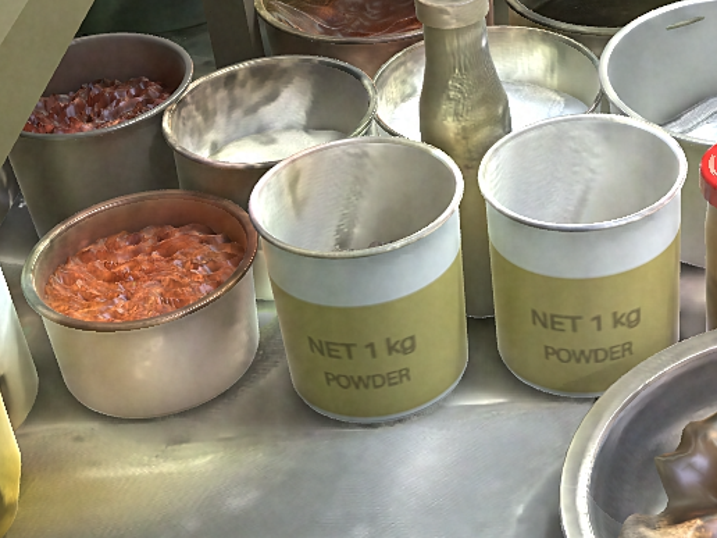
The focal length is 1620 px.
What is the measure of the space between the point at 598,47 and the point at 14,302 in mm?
425

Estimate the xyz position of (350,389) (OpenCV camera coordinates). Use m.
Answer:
(-0.004, 0.068, 0.916)

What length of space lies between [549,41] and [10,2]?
45.4 cm

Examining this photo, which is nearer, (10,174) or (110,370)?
(110,370)

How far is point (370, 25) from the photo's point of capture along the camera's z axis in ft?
3.977

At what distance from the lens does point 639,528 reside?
815 mm

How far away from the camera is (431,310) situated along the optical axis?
0.894 m

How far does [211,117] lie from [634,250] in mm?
350

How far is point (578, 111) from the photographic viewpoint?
1083 millimetres

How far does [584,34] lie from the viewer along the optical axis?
108.4cm

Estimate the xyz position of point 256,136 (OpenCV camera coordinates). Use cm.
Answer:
(-6.9, -9.0, 111.4)

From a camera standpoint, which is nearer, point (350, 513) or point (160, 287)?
point (350, 513)

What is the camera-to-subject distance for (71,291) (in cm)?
99.2

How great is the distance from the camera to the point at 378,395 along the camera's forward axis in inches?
36.07

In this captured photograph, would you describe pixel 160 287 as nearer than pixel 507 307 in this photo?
No

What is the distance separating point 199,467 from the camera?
926 millimetres

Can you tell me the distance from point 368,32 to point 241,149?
0.546 ft

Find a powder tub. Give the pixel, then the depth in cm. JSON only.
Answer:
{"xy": [339, 223], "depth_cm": 97.2}
